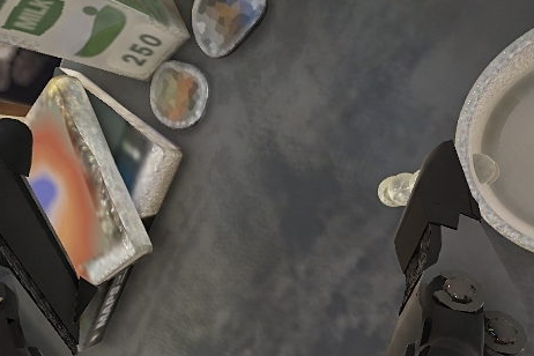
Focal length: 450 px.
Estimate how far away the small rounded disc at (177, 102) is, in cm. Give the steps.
Actual size ≈ 4.9 cm
Edge pixels: (171, 128), (187, 63)
Size in pixels = √((187 - 171)² + (128 - 63)²) = 67 px
Depth = focal length · actual size / size in pixels = 450 · 4.9 / 67 = 32.9 cm
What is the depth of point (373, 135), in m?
0.27
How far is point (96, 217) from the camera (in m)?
0.35
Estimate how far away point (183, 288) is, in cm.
36.7
